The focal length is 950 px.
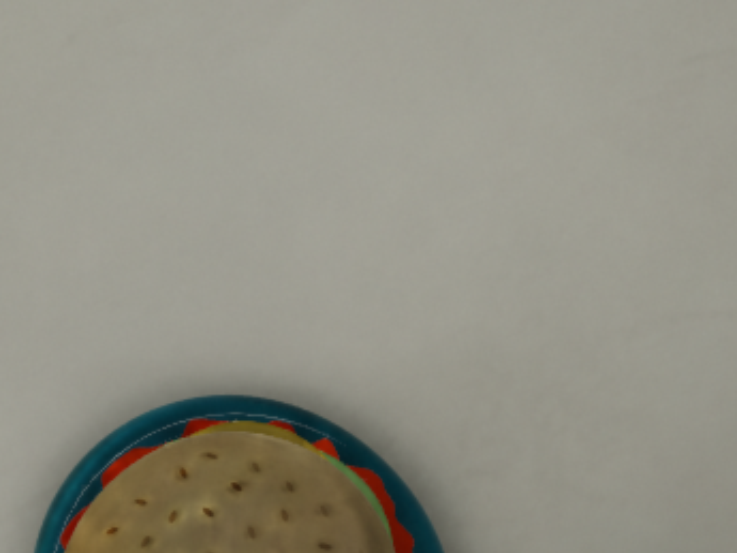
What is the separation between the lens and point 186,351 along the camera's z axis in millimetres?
239

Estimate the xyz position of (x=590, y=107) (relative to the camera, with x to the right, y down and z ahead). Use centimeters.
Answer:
(5.9, -4.5, 26.8)

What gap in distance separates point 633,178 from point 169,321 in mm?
128

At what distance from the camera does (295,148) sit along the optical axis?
0.257 meters

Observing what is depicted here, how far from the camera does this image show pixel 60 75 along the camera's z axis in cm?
25.5

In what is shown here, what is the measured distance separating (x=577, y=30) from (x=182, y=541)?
18.3cm

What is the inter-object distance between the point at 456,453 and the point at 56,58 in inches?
5.88

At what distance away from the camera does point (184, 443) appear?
6.86 inches

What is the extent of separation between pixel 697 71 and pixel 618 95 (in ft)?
0.075

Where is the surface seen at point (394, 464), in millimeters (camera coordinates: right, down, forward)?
(6, 47, 237)

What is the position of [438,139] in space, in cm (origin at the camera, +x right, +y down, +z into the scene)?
(1.8, -3.6, 26.1)

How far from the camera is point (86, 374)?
235 millimetres

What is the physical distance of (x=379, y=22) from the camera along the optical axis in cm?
26.9

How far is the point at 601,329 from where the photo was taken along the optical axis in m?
0.252

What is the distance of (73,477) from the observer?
218 millimetres

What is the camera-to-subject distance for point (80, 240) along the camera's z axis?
0.244 m
